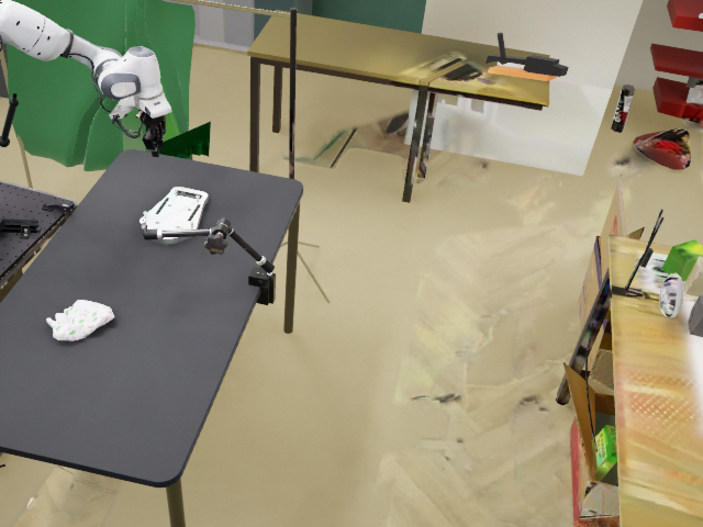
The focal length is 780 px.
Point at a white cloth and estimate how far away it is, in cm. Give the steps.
Position in the image: (87, 311)
Opposite edges: (52, 335), (103, 305)
Span in the image = √((103 - 52)² + (335 - 305)²) = 59 px
Real span ≈ 16.1 cm
Depth = focal length · real span / span in the image = 780 · 16.1 / 59 = 212.8 cm
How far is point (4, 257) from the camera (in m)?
2.382
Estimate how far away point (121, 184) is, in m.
2.714
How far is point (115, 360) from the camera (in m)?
2.119
